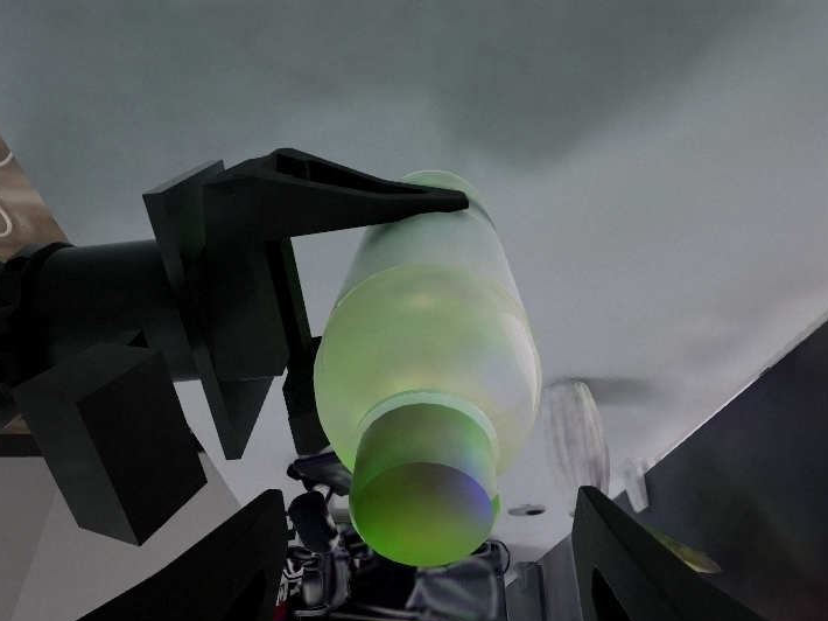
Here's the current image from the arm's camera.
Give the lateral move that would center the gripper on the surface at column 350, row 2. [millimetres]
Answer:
Something like 44 millimetres to the left.
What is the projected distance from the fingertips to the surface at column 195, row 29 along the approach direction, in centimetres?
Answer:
Around 21.9 centimetres forward.
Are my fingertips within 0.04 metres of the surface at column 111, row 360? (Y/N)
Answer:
N
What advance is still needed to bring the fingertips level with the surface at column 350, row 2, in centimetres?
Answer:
Approx. 21.8 centimetres.
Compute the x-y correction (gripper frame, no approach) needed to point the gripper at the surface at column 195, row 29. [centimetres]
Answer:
You'd move 12.1 centimetres to the left and 9.3 centimetres up.
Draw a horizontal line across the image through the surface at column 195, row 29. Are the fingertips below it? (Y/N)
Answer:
Y.
